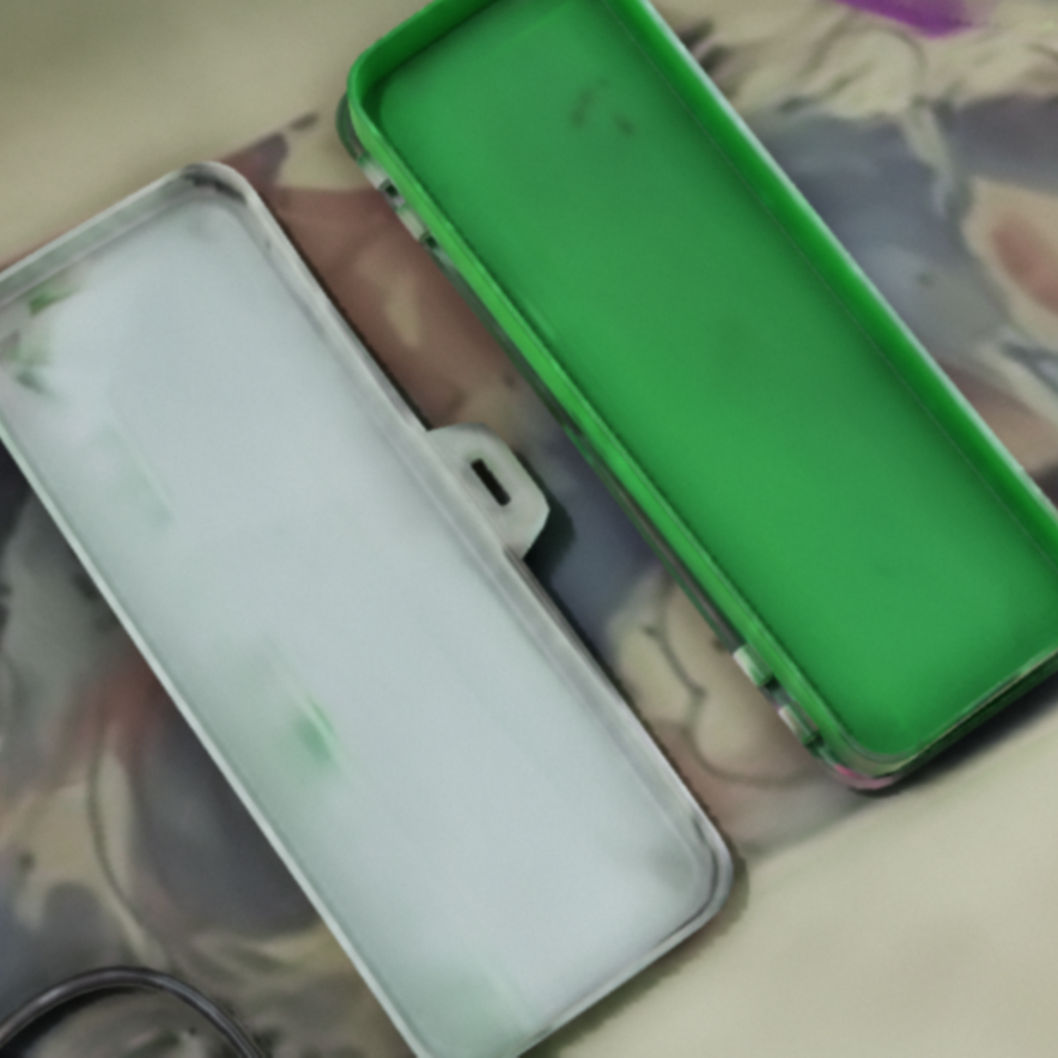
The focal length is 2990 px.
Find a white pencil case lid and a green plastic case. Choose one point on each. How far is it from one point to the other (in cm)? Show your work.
White pencil case lid: pixel (552, 885), depth: about 63.5 cm
Green plastic case: pixel (598, 155), depth: about 68.7 cm
Difference in the image plane: about 16.0 cm
Depth difference = 68.7 - 63.5 = 5.2 cm
Total distance = sqrt(difference in the image plane^2 + depth difference^2) = sqrt(16.0^2 + 5.2^2) = 16.8 cm
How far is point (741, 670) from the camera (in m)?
0.66
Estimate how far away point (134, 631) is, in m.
0.64
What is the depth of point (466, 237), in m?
0.68
